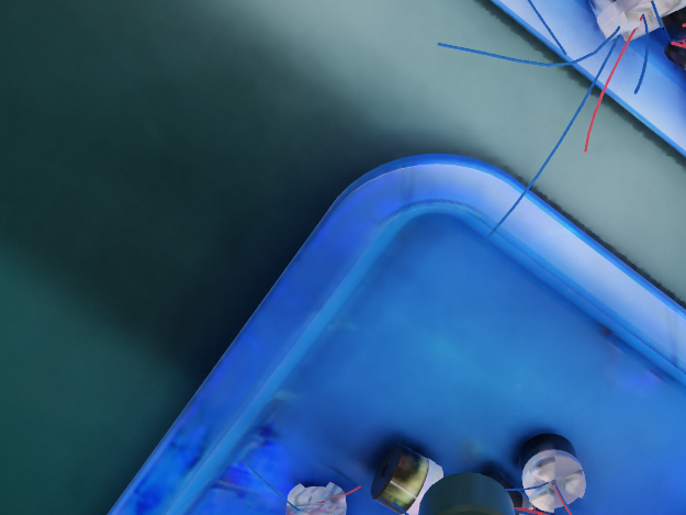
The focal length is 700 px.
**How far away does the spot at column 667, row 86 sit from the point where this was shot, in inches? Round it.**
Roughly 7 inches from the viewpoint.

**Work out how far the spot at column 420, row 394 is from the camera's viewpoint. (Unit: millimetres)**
Around 232 millimetres.

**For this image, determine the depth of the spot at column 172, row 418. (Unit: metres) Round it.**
0.25 metres, roughly.

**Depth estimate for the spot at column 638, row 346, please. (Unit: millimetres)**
About 205 millimetres from the camera.

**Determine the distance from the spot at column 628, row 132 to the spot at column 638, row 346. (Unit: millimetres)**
Roughly 65 millimetres in a straight line.

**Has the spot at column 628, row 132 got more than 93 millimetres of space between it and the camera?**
Yes.

